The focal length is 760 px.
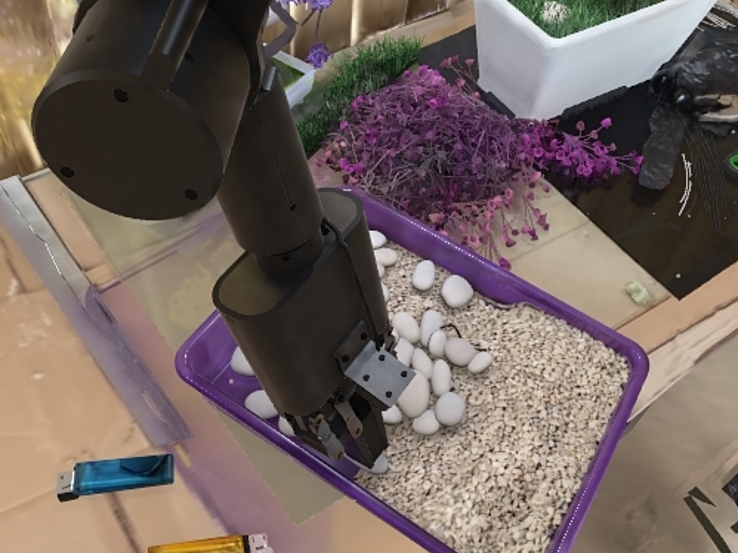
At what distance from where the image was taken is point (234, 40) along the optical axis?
10.13 inches

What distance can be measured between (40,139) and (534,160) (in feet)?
1.969

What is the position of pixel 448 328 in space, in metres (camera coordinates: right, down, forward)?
(0.065, 0.043, 0.621)

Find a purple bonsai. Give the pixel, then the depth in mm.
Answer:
[296, 74], 779 mm

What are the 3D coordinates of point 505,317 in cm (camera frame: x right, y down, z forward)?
(11.3, 3.4, 63.4)

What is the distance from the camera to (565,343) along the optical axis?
602 mm

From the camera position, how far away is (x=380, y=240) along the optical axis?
656 millimetres

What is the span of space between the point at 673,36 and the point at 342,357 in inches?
22.79

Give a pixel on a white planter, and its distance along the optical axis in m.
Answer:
(573, 68), 0.745 m

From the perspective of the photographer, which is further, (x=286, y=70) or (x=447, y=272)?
(x=286, y=70)

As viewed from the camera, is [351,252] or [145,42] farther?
[351,252]

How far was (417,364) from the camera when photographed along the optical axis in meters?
0.583

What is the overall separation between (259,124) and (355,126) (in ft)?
1.417

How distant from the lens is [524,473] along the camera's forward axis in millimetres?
541

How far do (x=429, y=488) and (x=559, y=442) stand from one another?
0.104 metres

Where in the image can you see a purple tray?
(213,358)

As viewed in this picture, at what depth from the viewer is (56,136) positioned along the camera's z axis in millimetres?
234

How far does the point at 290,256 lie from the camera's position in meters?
0.377

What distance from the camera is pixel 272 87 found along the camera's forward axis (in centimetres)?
31.6

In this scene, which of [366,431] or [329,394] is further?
[366,431]
